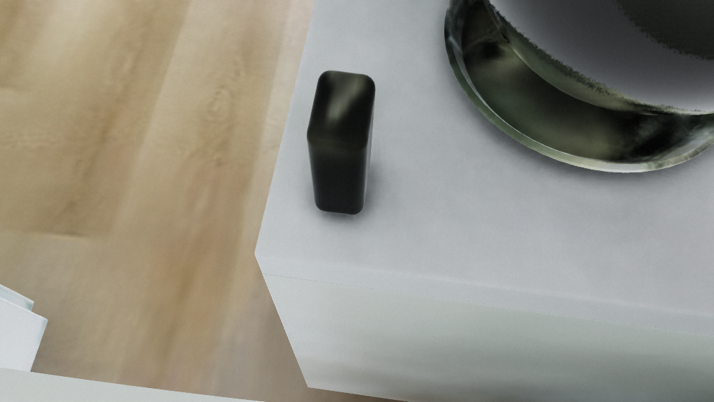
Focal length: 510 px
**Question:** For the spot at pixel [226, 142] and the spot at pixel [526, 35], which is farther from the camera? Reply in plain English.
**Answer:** The spot at pixel [226, 142] is deeper.

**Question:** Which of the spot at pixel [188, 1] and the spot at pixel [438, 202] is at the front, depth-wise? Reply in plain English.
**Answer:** Going with the spot at pixel [438, 202].

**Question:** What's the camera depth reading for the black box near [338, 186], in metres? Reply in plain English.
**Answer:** Its depth is about 0.242 m.

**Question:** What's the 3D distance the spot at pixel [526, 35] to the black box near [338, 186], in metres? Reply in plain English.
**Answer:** ~0.107 m

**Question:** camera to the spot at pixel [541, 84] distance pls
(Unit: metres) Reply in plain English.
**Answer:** The camera is 0.312 m from the spot at pixel [541, 84].

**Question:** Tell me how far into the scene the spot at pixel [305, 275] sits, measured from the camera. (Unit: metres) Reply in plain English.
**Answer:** Looks like 0.280 m.

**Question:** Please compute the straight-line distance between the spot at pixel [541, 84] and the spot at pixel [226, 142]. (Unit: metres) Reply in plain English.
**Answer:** About 0.795 m apart.

